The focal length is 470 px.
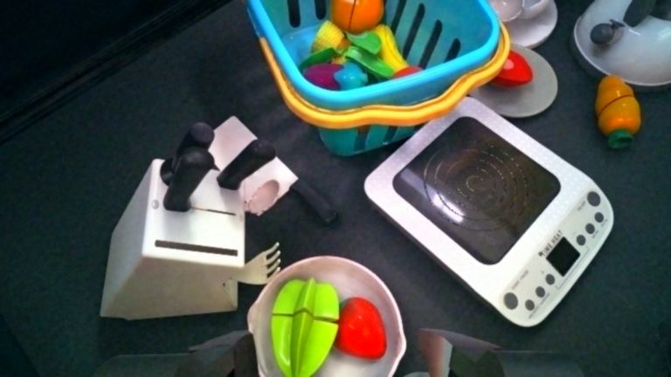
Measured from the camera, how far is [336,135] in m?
0.412

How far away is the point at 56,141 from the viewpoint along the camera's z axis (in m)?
0.477

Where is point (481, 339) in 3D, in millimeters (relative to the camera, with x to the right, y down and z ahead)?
(119, 123, 382)

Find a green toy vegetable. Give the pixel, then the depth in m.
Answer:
(293, 356), 0.336 m

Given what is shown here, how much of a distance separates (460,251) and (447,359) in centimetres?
23.0

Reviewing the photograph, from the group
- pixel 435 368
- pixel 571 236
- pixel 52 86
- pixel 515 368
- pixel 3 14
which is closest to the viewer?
pixel 515 368

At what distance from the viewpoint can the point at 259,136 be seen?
478 millimetres

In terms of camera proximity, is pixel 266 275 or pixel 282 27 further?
pixel 282 27

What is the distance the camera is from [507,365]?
0.388 ft

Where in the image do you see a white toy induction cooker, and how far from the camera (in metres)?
(472, 219), 0.395 metres

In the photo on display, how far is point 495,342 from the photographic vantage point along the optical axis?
0.381 meters

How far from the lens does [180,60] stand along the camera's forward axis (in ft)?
1.733

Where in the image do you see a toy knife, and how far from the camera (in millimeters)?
[240, 166], 296 millimeters

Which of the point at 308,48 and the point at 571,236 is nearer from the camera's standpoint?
the point at 571,236

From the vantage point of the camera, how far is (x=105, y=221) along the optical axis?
17.09 inches

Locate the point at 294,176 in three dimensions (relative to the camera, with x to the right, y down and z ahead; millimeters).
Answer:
(-39, -11, 446)

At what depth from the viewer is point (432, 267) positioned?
0.411 metres

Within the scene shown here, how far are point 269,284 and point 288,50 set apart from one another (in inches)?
11.12

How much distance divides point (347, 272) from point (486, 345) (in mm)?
245

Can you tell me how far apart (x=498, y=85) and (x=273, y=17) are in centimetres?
25.1
